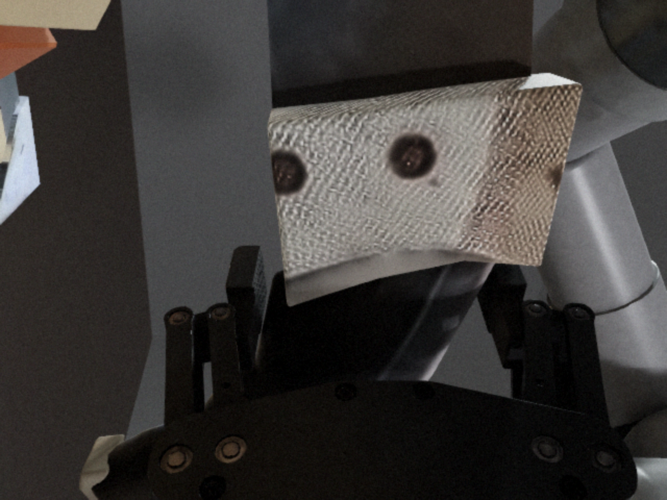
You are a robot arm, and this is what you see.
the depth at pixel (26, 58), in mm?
141 millimetres

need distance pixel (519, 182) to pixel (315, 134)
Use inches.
2.0 inches

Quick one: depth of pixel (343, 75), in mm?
137 millimetres

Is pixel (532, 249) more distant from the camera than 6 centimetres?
yes

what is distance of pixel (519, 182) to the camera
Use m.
0.132 metres

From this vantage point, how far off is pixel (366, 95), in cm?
13.9 centimetres

